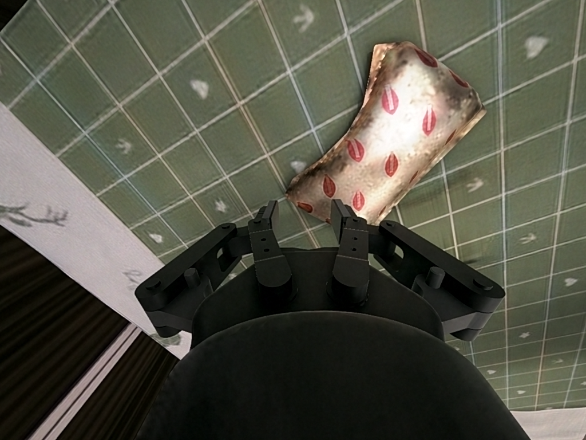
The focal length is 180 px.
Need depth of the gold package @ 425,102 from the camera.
138 millimetres.

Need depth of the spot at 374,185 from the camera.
166 millimetres.

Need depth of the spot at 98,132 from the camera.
181 millimetres.

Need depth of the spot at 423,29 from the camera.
139 millimetres.

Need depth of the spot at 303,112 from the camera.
166 millimetres.

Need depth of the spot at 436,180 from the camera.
188 millimetres.

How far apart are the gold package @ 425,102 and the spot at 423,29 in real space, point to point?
56 millimetres.

